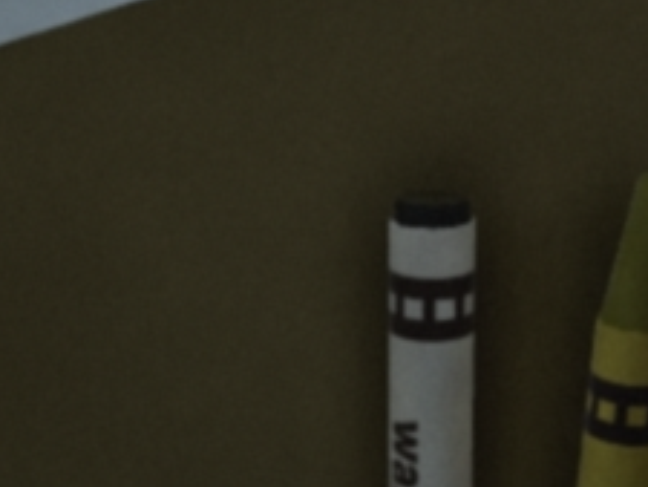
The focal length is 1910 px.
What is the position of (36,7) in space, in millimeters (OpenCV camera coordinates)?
(-7, -6, 49)

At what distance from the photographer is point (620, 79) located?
0.570 ft

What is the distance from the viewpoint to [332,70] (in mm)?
177

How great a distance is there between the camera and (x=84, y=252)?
0.605 feet

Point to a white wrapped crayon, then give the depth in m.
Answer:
(442,324), 0.173 m

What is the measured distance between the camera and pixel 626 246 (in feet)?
0.563

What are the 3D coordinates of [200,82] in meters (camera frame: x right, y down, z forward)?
(-0.011, -0.015, 0.179)

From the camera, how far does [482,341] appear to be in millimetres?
182

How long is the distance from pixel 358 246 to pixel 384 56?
1.8 cm

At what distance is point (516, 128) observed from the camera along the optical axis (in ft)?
0.578

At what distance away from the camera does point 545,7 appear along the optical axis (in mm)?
173

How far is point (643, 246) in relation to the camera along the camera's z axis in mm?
170
